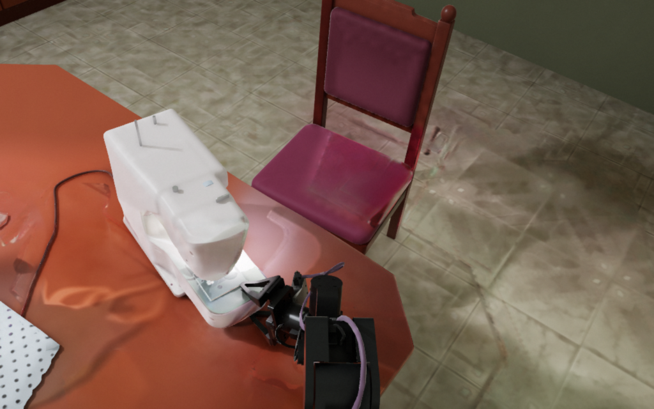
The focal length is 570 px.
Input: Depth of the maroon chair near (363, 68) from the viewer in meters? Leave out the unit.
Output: 1.9
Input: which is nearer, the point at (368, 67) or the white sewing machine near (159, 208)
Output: white sewing machine near (159, 208)
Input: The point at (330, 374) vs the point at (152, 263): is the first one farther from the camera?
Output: No.
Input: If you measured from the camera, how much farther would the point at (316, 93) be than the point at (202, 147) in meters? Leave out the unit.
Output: 1.0
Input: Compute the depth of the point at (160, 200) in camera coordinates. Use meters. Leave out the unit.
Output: 1.0
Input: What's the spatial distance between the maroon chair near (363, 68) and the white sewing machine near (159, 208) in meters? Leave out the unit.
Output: 1.1
